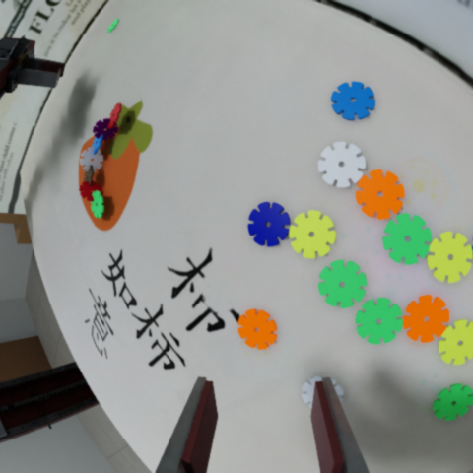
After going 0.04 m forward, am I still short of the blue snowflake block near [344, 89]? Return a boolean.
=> True
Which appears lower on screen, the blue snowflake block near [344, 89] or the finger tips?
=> The finger tips.
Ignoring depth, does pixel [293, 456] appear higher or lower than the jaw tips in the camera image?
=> Lower.
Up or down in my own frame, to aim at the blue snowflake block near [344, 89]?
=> Up.
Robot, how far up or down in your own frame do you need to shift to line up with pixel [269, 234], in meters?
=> Up 0.056 m.
